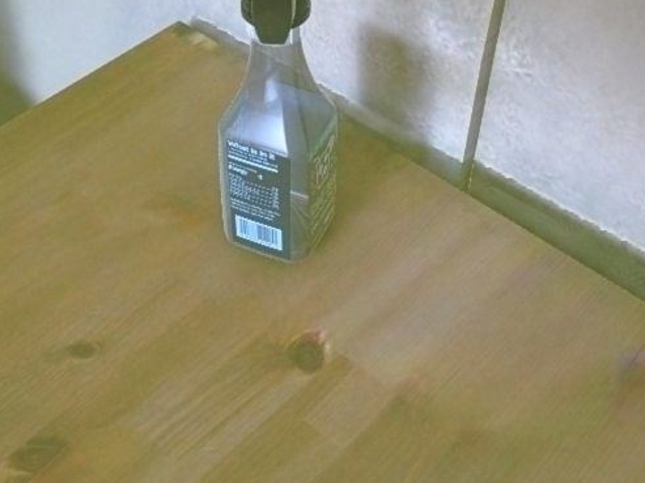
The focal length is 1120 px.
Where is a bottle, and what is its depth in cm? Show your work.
Position in the image: (259, 186)
Edge pixels: (218, 142), (335, 142)
Apparent span = 335 - 218 = 117 px
Actual span ≈ 7.9 cm
Depth = focal length × actual span / apparent span = 1120 × 7.9 / 117 = 75.6 cm
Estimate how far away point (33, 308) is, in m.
0.740
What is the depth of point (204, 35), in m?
0.954
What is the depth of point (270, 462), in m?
0.663
